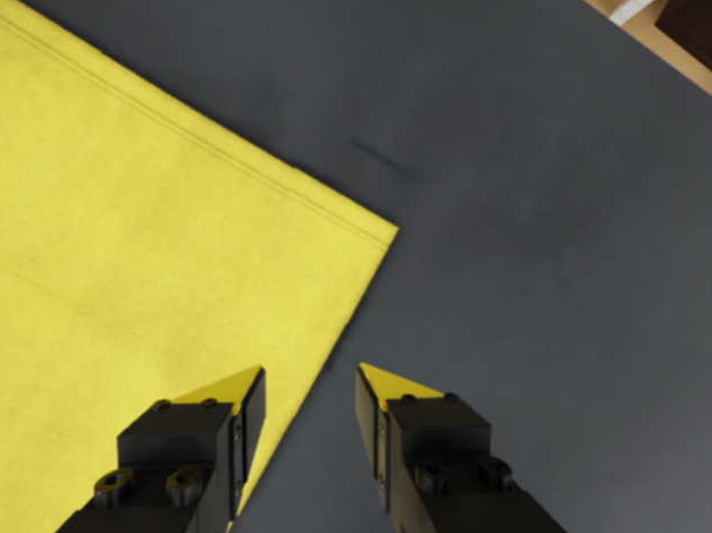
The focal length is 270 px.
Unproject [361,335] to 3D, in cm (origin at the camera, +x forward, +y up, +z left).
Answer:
(19.1, -4.8, 0.0)

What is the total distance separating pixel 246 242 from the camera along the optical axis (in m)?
0.169

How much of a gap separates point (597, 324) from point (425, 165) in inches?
6.97

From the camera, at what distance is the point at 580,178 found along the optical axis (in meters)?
0.228

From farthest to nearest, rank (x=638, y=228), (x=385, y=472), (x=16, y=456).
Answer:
(x=638, y=228), (x=16, y=456), (x=385, y=472)

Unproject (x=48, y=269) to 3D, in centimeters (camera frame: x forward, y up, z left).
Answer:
(14.2, -0.2, 18.9)

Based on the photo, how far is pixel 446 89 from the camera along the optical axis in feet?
0.673

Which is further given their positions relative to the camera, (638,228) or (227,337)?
(638,228)

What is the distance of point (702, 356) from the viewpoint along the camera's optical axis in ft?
0.823

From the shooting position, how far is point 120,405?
151 mm

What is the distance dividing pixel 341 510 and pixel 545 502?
0.153 meters

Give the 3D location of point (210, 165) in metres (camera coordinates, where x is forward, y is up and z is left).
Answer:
(0.164, 0.065, 0.095)

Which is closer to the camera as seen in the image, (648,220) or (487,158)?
(487,158)

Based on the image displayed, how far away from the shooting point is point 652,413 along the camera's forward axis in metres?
0.241

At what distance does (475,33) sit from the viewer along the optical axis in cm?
21.0

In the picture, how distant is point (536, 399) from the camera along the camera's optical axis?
220 mm

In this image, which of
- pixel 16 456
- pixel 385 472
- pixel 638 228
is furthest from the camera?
pixel 638 228

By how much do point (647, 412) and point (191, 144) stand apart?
0.383m

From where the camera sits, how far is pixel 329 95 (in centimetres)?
18.6

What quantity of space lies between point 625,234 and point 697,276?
0.232ft

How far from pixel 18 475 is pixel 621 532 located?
42.2 cm

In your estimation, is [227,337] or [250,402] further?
[227,337]

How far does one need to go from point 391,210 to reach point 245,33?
5.94 inches
